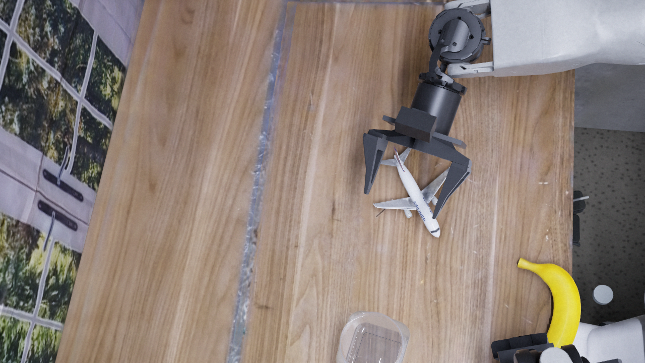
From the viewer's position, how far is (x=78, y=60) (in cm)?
111.8

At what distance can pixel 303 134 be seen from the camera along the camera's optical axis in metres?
1.18

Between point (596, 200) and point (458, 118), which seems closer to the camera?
point (458, 118)

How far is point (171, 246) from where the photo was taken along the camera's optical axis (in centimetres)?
113.9

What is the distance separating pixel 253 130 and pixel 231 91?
3.36 inches

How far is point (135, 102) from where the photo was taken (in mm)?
1242

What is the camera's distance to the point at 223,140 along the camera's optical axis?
119.3cm

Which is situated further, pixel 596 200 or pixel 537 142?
pixel 596 200

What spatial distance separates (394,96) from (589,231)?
0.99 m

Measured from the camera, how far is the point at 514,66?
0.87 metres

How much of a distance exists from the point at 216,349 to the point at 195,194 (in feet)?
0.81

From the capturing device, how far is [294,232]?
1120 mm

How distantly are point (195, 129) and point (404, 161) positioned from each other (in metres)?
0.35

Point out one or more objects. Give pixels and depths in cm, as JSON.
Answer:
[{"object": "toy airplane", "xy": [413, 191], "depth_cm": 109.2}, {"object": "banana", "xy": [559, 333], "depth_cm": 98.4}]

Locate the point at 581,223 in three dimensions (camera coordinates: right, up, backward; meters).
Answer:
(0.687, -0.110, -1.947)

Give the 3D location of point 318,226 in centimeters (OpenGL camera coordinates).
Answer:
(-0.7, -6.9, -111.8)

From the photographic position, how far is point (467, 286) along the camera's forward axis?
1.05 metres

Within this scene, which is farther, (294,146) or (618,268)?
(618,268)
